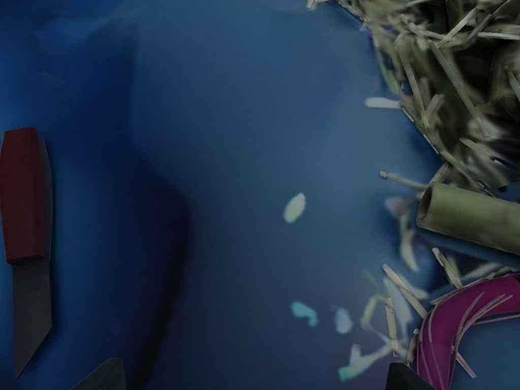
Operator: Would you need to slide right to line up with the spot at pixel (394, 43)? (yes/no)
Robot: yes
Operator: Would you need to slide right to line up with the green hollow tube at pixel (443, 210)? (yes/no)
Robot: yes
Operator: Would you need to slide right to line up with the curved purple band at pixel (506, 297)? (yes/no)
Robot: yes
Operator: Would you need to slide right to line up with the spot at pixel (50, 58)? (yes/no)
Robot: no
Operator: Would you need to slide right to line up with the spot at pixel (314, 343)? (yes/no)
Robot: yes
